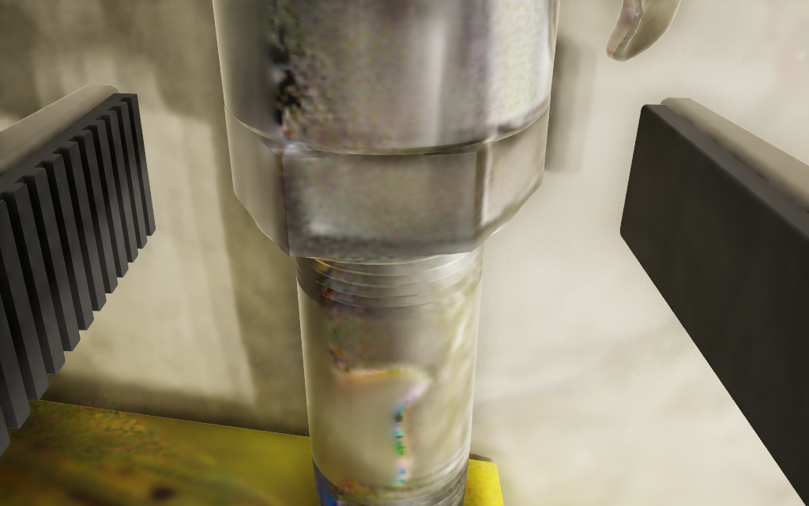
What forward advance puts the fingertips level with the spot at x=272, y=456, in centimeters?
0.7 centimeters
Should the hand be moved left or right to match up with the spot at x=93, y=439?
Left
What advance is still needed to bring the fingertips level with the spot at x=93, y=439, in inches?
0.4 inches
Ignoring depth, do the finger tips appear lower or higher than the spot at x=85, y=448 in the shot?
Higher
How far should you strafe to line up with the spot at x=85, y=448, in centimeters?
Left by 6.3 centimeters
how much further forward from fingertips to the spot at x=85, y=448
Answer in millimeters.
7 millimeters
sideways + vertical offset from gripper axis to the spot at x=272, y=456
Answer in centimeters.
Left by 2.5 centimeters, down by 6.9 centimeters
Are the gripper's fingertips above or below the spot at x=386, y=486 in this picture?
Above
